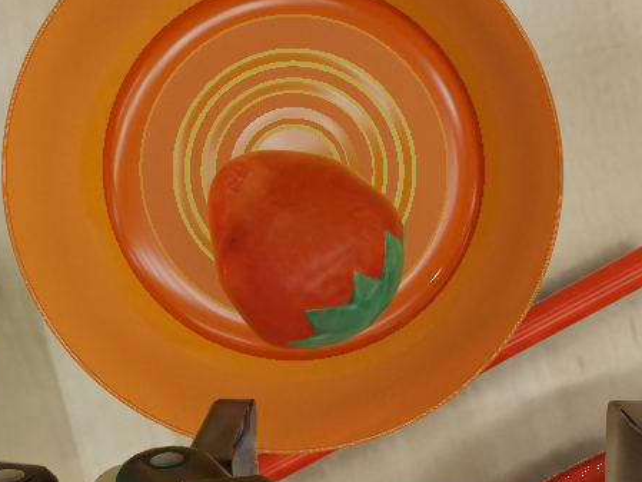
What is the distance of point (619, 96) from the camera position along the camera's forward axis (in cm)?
27.6

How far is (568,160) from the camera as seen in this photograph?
27.8 cm

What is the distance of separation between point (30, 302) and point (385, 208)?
0.335 ft

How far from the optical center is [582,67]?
0.28 m

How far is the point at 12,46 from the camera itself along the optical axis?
279 mm

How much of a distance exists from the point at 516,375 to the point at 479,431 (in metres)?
0.02

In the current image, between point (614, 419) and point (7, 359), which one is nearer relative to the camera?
point (614, 419)

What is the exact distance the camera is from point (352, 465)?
28.8 centimetres

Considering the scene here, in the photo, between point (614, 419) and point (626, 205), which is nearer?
point (614, 419)

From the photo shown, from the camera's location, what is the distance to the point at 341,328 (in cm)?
24.5

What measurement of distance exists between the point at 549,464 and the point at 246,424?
147 millimetres

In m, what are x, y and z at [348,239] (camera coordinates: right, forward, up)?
(0.006, 0.235, 0.000)

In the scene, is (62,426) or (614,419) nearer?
(614,419)

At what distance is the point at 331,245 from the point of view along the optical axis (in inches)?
9.23

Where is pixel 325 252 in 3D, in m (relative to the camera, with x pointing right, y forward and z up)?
(0.001, 0.234, -0.002)

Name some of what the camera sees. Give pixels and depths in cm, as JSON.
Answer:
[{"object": "red toy", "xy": [345, 262], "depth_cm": 23.5}, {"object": "red cylinder", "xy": [596, 285], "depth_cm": 27.1}]

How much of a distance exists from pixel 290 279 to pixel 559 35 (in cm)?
9.9

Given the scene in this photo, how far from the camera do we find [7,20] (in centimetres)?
27.9
